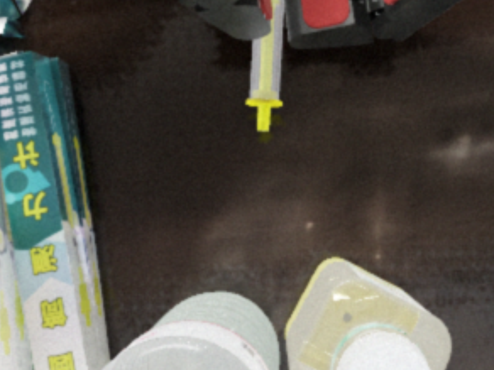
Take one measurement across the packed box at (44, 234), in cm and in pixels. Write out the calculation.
Physical span ≈ 4.3 cm
Opposite edges: (12, 240), (81, 229)
Span in the image = √((81 − 12)² + (240 − 229)²) = 70 px
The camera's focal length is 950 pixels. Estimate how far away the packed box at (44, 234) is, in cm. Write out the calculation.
Distance = focal length × physical span / span in the image = 950 × 4.3 / 70 = 58.4 cm
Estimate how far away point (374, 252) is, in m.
0.64
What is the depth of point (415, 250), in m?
0.64
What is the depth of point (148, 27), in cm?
65.6
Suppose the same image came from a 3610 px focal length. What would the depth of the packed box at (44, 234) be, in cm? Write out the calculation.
Distance = focal length × physical span / span in the image = 3610 × 4.3 / 70 = 221.8 cm
